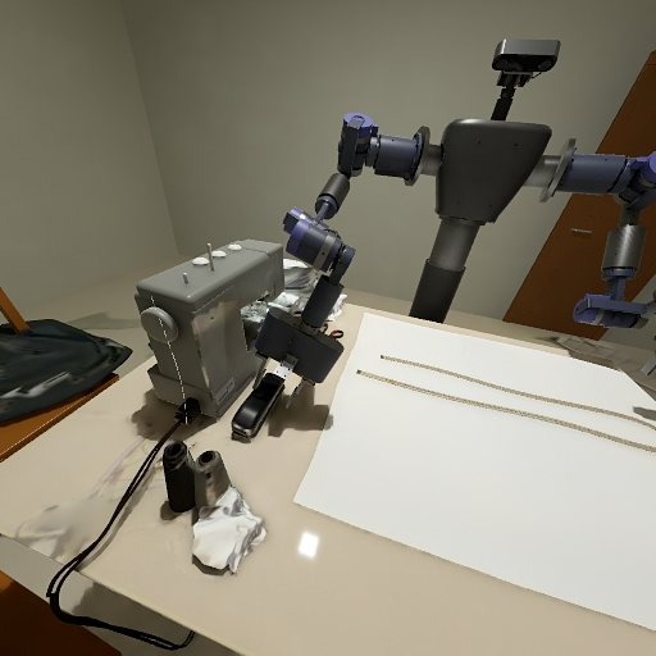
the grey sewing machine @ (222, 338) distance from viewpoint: 18.8 inches.
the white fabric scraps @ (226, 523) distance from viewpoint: 14.1 inches.
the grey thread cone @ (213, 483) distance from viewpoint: 14.1 inches.
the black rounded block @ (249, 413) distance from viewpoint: 19.5 inches.
